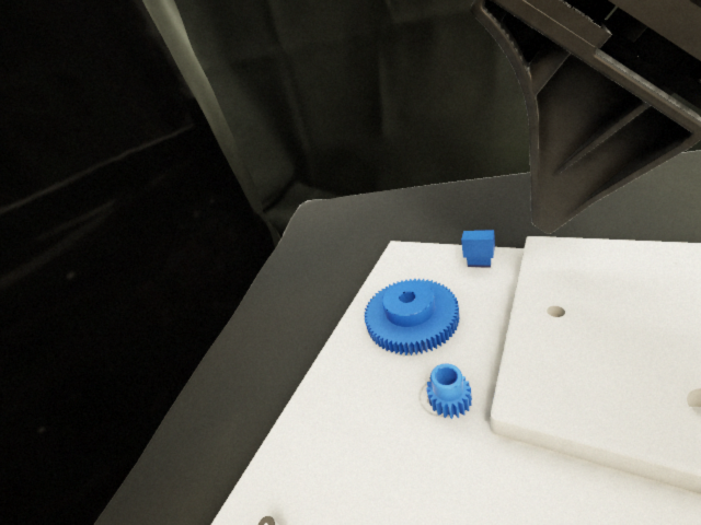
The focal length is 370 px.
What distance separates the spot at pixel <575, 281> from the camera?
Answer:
I'd estimate 22.2 centimetres.
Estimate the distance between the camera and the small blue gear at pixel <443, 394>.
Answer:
Estimated at 18.2 centimetres.
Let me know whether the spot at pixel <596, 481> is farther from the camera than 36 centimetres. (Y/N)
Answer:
N
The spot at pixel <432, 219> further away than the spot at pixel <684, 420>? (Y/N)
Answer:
Y
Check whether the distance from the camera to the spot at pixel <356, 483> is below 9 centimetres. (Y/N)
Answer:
N
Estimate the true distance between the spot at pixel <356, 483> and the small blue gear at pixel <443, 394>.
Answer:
The distance is about 5.9 centimetres.
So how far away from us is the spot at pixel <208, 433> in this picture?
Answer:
I'd estimate 22.1 centimetres.
